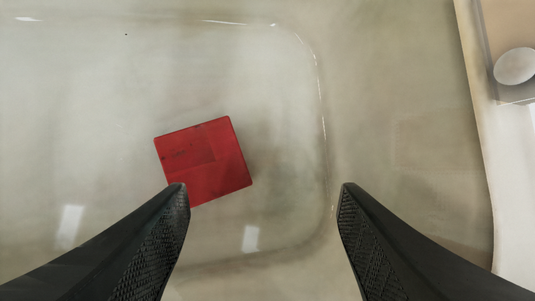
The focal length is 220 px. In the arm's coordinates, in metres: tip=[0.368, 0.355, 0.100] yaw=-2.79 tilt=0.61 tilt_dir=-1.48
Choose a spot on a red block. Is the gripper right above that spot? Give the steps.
Red block: pixel (221, 174)
Spot straight below the gripper: (246, 188)
Error right in the picture: about -0.020 m
Error up in the picture: about 0.012 m
Picture right, in the arm's axes = (cos(yaw), sin(yaw)) = (cos(-2.79), sin(-2.79)) = (-0.939, -0.344)
Picture up, in the arm's axes = (-sin(yaw), cos(yaw)) = (0.344, -0.939)
Move = error right * picture right + error up * picture up = -0.020 * (-0.939, -0.344) + 0.012 * (0.344, -0.939) = (0.023, -0.004) m
Goal = tip + move = (0.368, 0.355) + (0.023, -0.004) = (0.391, 0.351) m
Length of the move = sqrt(0.023^2 + (-0.004)^2) = 0.023 m
Lined up (within 0.02 m)? 0.023 >= 0.02, so no
